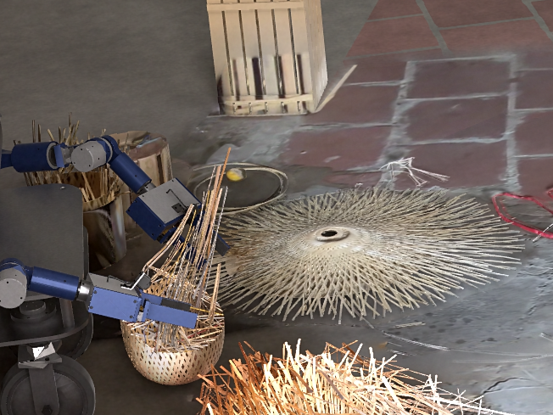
- In this picture, how far from the camera is the pale hoop rings at (261, 167)? A rough figure will do. Don't use digits.
- four hundred ninety-six centimetres
- From the camera, how far is the pale wooden crate at (250, 47)? A rough figure will do. Don't use digits.
- five hundred twenty-six centimetres
- So how far away from us is the red looped cord at (539, 232) in this picture? A rough figure will do. Don't use digits.
- four hundred forty-eight centimetres
- How far away does pixel (442, 176) sit from the point where this was shot? A rough figure will do. Don't use digits.
- four hundred eighty-two centimetres
- What's the depth to pixel (58, 315)? A rough figure will do. Don't use digits.
- three hundred sixty-eight centimetres
- Tell me whether pixel (205, 328) is closer to the camera than pixel (301, 30).
- yes
- I want to know how far pixel (335, 211) is from the camera. A rough figure will do. Don't use digits.
- four hundred sixty-six centimetres
- Check if pixel (76, 286) is closer to camera than pixel (131, 341).
- yes
